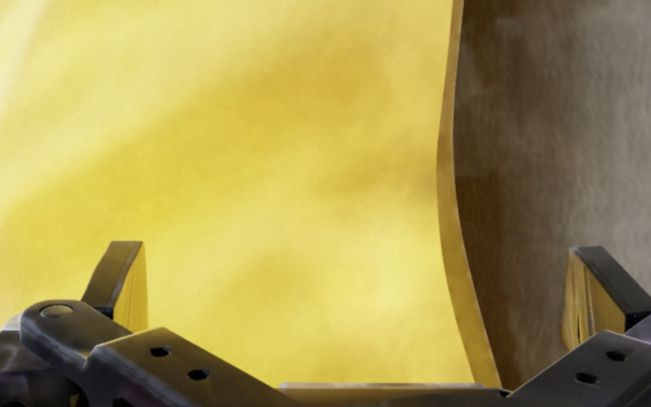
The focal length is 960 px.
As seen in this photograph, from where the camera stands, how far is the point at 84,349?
0.138 m

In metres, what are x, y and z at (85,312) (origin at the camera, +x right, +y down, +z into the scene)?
(-0.038, 0.017, 0.151)

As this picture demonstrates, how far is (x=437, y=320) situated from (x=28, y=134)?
0.494 feet

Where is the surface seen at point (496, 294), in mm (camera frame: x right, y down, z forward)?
(59, 32, 335)

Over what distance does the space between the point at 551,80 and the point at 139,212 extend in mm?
125

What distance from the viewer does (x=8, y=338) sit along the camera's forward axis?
155mm

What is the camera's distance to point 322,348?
0.796 feet

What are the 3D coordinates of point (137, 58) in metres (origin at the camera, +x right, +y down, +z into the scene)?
(-0.054, -0.041, 0.276)

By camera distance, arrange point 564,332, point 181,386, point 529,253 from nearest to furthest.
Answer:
point 181,386 < point 564,332 < point 529,253

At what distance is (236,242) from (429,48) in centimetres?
7.3

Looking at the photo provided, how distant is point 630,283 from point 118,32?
0.172 metres

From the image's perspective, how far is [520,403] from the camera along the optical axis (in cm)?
7.7

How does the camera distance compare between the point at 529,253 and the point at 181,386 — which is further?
the point at 529,253

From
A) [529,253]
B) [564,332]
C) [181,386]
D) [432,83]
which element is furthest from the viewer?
[529,253]

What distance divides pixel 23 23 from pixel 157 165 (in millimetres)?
94

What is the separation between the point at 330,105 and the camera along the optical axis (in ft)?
0.780

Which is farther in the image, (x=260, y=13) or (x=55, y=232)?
(x=55, y=232)

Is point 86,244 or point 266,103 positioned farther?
point 86,244

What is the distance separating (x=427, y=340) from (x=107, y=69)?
0.412 feet

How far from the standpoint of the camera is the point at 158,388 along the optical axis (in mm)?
119

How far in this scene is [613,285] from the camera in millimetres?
173

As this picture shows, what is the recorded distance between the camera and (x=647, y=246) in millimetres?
275

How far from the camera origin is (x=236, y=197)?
256 mm
